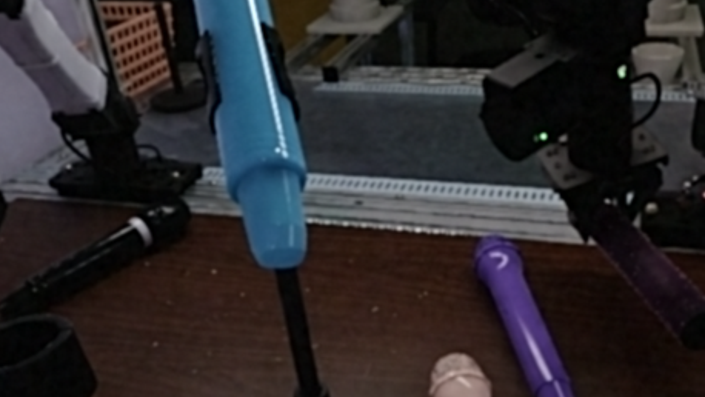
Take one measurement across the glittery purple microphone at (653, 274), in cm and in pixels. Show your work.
True size ≈ 3.7 cm
Opposite edges: (636, 290), (669, 260)
Size in pixels = √((669 - 636)² + (290 - 260)²) = 45 px
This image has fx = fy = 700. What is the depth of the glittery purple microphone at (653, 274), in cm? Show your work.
Depth = focal length × true size / size in pixels = 700 × 3.7 / 45 = 57.6 cm
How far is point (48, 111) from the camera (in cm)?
112.4
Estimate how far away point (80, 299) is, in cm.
77.0
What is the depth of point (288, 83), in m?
0.30
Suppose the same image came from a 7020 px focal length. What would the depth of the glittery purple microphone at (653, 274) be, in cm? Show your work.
Depth = focal length × true size / size in pixels = 7020 × 3.7 / 45 = 577.2 cm
